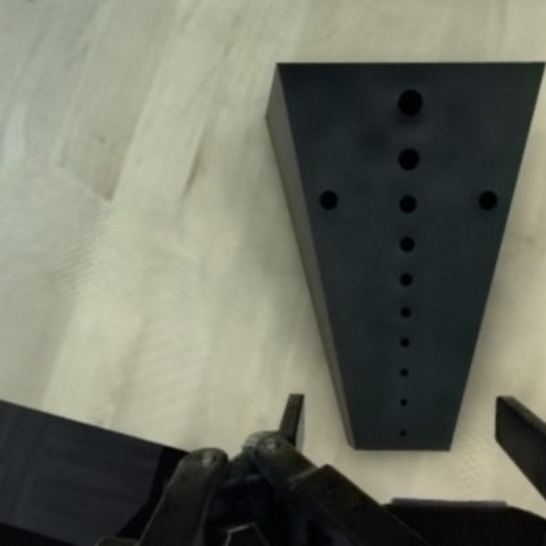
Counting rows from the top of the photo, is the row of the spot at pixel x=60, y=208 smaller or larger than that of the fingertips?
smaller
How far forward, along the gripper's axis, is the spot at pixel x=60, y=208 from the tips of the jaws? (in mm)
36
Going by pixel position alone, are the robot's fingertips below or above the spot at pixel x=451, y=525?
above
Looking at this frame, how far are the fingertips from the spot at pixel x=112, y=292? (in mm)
169
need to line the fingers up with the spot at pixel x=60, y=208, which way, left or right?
left
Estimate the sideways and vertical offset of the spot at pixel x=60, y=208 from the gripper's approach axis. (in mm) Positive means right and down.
(-196, -101)
